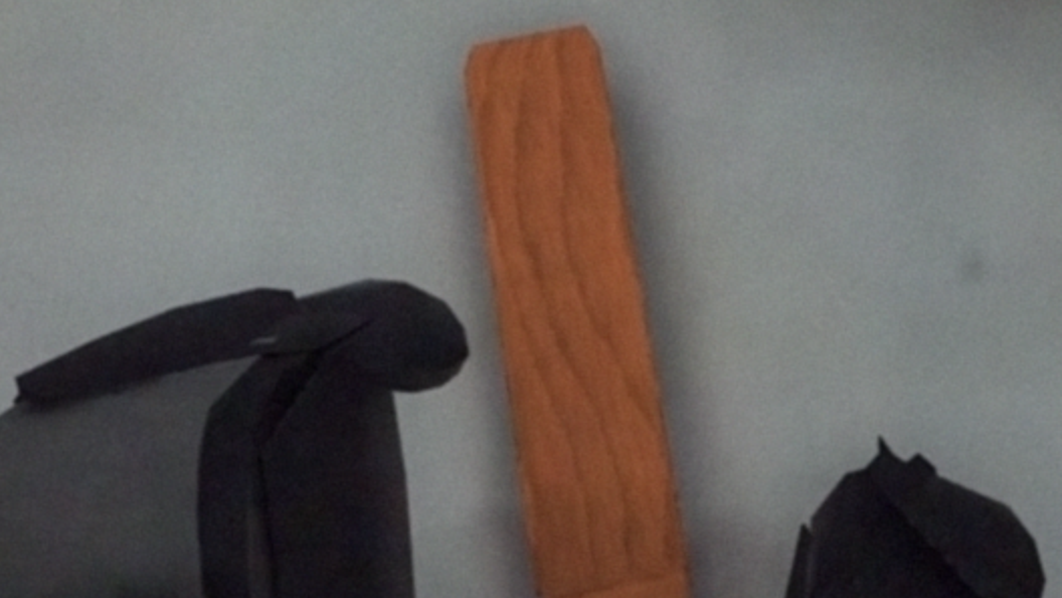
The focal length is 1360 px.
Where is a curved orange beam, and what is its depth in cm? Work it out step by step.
Position in the image: (568, 393)
Edges: (531, 559), (685, 549)
Span in the image = √((685 - 531)² + (559 - 549)²) = 154 px
Real span ≈ 1.5 cm
Distance from the camera = focal length · real span / span in the image = 1360 · 1.5 / 154 = 13.2 cm
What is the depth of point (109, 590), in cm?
7.0
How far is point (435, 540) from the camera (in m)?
0.14
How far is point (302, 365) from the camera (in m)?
0.08
